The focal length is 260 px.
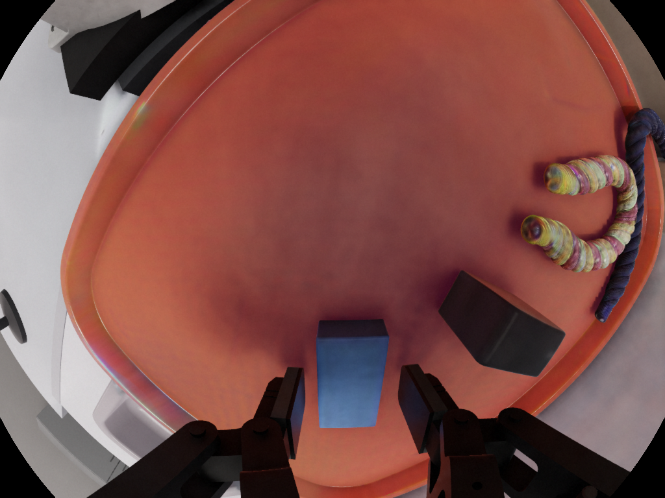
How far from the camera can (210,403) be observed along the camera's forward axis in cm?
12.8

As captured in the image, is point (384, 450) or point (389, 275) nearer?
point (389, 275)

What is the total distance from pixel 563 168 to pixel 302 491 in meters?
0.279

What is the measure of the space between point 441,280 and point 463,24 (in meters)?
0.124

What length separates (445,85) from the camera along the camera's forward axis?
0.281 feet

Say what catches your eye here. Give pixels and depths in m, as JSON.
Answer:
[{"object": "blue block", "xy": [340, 361], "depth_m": 0.099}, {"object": "black box", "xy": [479, 320], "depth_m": 0.078}]

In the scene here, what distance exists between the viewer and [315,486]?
0.153 m

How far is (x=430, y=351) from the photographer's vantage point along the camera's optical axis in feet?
0.383

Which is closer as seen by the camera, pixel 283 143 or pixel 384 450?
pixel 283 143

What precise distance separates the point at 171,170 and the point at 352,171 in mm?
79

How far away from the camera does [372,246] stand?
103 millimetres

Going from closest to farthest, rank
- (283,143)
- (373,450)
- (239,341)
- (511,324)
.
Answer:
(511,324) < (283,143) < (239,341) < (373,450)

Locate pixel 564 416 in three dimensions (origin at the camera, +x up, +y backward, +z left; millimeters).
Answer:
(-123, -103, -170)

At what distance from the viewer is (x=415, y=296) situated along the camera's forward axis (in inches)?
4.29

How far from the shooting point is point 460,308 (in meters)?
0.092

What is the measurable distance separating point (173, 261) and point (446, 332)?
5.35 inches

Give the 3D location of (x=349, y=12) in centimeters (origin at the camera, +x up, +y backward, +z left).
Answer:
(10.2, -7.7, -0.7)

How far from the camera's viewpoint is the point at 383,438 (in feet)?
0.445
